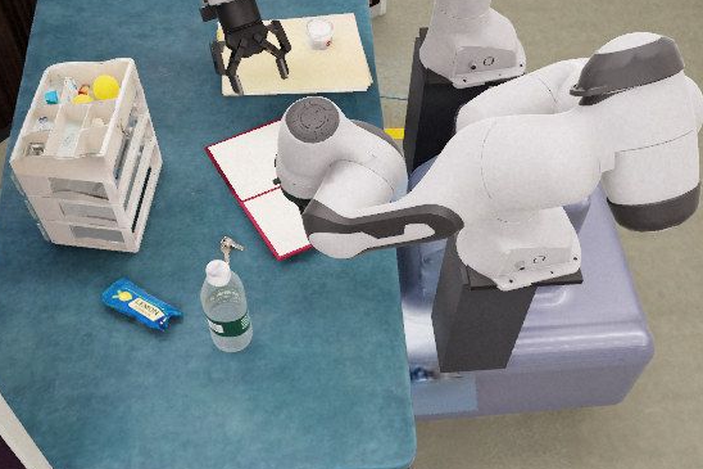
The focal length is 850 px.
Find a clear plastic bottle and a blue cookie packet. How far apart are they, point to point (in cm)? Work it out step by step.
Clear plastic bottle: pixel (223, 321), depth ~ 127.9 cm
Blue cookie packet: pixel (148, 315), depth ~ 137.4 cm
Difference across the image ~ 14.2 cm
Depth difference = 137.4 - 127.9 = 9.5 cm
Straight-line distance = sqrt(difference across the image**2 + depth difference**2) = sqrt(14.2**2 + 9.5**2) = 17.1 cm
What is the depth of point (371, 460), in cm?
130.1
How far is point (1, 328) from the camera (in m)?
1.372
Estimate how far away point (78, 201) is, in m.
1.359
